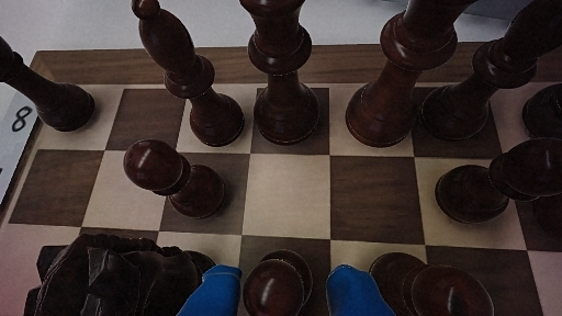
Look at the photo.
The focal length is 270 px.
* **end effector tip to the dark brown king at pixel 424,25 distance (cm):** 7.9
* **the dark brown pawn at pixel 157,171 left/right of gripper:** left
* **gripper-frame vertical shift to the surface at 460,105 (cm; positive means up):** 3.4
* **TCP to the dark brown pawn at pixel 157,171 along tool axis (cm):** 1.6
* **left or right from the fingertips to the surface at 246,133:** left
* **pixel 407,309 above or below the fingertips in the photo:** below
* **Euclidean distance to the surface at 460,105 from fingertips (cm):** 9.6
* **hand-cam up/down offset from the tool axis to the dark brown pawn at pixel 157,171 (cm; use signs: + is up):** 2.5
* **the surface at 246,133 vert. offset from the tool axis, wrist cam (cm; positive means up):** 1.4
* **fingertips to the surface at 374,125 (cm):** 7.1
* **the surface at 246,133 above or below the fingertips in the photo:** above
